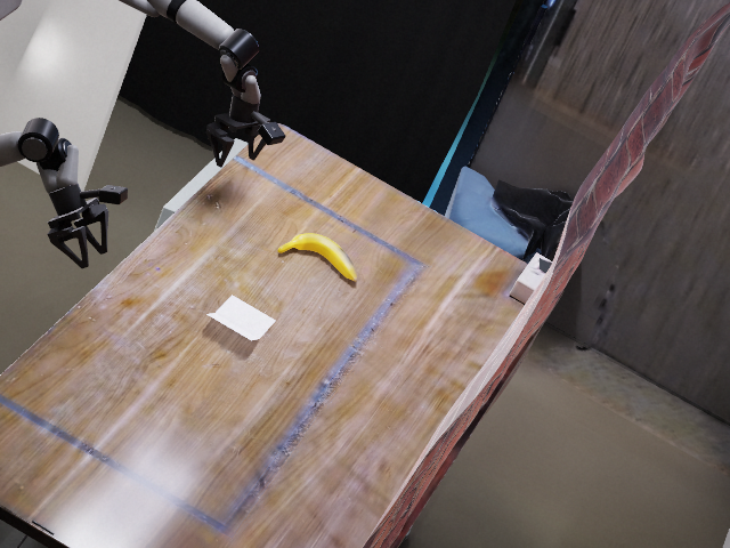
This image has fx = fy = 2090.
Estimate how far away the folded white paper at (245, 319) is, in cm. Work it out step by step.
True size ≈ 10.0 cm
Edge pixels: (221, 306), (265, 331)
Size in the image = √((265 - 221)² + (331 - 306)²) = 51 px
Distance = focal length · true size / size in the image = 2090 · 10.0 / 51 = 409.8 cm
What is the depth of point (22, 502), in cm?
346.4
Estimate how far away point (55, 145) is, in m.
3.760
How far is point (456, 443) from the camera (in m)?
4.012
